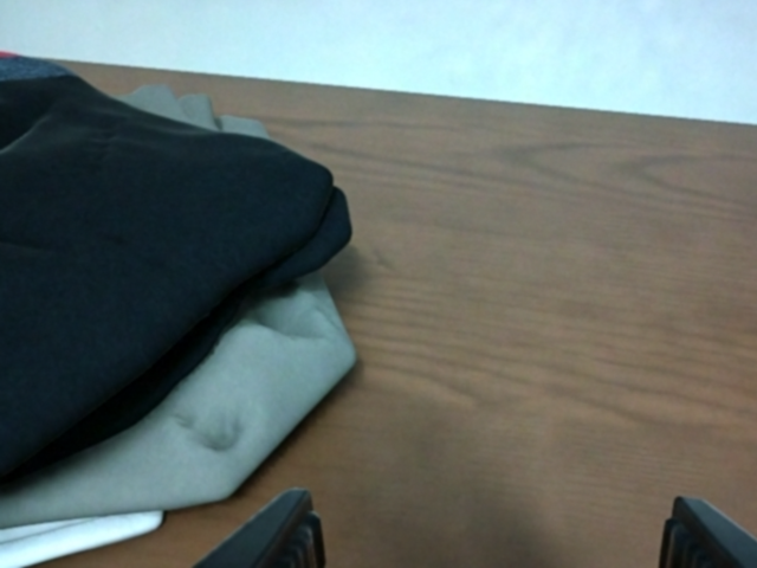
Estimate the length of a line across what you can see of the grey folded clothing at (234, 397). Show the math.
Physical size: about 12.2 cm
Edge pixels: (78, 519), (339, 317)
Size in pixels = sqrt((339 - 78)^2 + (519 - 317)^2) = 330 px
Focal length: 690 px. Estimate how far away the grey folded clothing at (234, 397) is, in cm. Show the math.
Depth = focal length * physical size / size in pixels = 690 * 12.2 / 330 = 25.5 cm
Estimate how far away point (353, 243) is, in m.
0.415
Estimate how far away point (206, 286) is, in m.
0.256
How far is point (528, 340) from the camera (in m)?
0.354
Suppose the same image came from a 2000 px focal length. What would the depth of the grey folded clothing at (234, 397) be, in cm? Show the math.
Depth = focal length * physical size / size in pixels = 2000 * 12.2 / 330 = 73.9 cm
